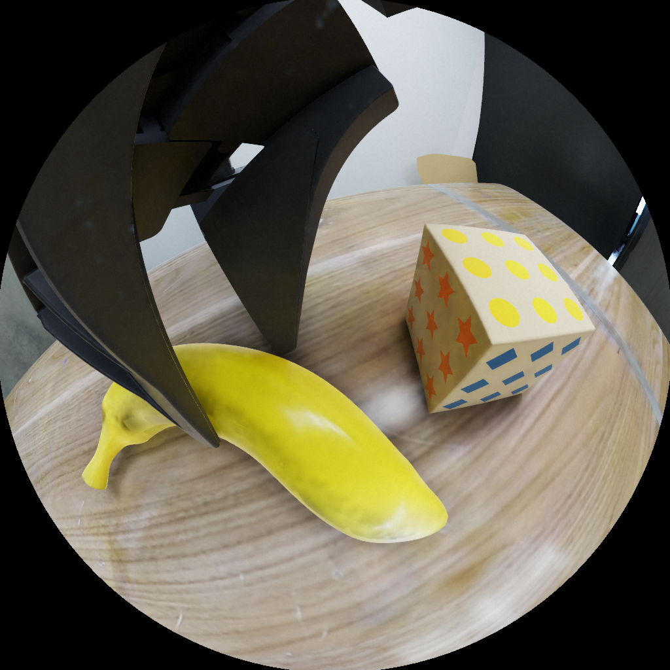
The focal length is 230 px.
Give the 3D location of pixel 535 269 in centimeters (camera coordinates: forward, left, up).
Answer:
(6.2, -7.5, 2.5)

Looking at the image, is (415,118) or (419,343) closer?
(419,343)

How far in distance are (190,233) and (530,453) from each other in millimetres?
1156

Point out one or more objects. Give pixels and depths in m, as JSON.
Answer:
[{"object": "toy banana", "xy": [317, 418], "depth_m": 0.061}, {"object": "patterned cube", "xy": [519, 323], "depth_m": 0.049}]

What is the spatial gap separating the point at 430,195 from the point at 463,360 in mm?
253

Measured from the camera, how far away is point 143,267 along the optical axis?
0.026 m

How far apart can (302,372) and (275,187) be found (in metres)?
0.066

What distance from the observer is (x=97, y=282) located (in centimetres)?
1.9

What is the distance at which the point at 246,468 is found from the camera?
0.083 m

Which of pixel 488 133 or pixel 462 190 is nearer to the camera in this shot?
pixel 462 190

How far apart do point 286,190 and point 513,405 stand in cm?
13.6

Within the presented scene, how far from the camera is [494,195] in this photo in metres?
0.250

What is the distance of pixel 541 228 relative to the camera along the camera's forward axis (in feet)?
0.644

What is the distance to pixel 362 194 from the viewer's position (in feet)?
0.751

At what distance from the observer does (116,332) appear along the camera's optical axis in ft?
0.079

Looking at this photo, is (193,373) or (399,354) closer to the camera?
(193,373)

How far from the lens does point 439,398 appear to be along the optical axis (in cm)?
8.0

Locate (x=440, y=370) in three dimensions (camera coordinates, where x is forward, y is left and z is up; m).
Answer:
(0.078, -0.038, -0.013)
